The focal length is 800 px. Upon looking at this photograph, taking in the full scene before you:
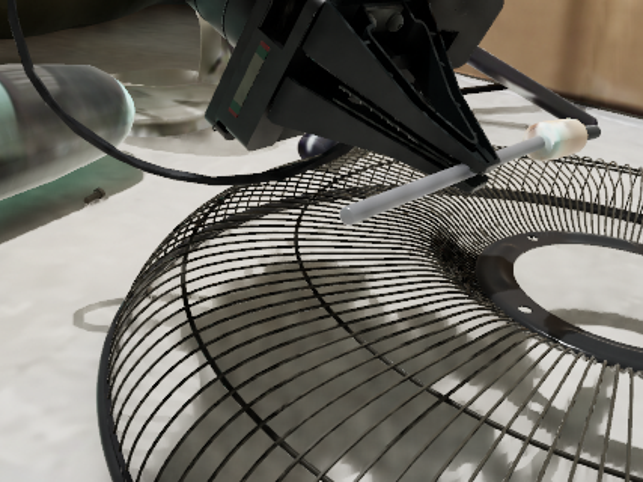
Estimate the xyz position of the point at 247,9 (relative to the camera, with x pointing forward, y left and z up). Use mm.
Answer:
(305, 28, 88)

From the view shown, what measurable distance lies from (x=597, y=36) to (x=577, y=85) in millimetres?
64

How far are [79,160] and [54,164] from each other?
2.8 cm

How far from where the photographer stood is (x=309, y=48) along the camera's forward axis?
28.7cm

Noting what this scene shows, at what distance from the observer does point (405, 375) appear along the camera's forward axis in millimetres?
301

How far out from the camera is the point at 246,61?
305mm

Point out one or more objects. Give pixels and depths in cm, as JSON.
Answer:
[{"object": "black fan cage", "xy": [500, 294], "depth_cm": 40.0}]

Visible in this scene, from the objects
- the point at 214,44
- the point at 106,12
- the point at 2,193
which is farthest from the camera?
the point at 106,12

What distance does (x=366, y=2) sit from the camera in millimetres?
295

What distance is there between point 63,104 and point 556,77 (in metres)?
0.710

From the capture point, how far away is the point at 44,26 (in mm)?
1027

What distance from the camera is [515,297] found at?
1.308 feet

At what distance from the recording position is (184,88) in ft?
2.654

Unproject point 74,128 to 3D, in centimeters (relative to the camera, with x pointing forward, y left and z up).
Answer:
(41.3, 12.7, 5.8)

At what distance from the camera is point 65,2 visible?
3.321 ft

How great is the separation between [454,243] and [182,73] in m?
0.512

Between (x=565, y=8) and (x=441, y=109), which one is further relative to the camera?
(x=565, y=8)
